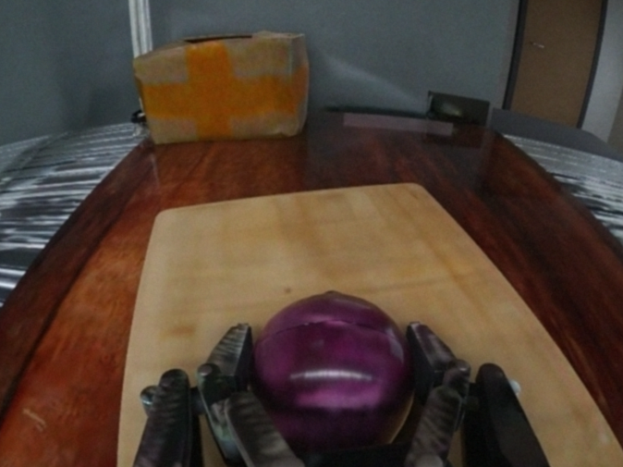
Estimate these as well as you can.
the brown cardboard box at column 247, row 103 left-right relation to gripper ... left
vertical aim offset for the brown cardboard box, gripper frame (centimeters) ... up by 13.3
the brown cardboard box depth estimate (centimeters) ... 39.8
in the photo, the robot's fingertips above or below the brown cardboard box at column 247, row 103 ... below
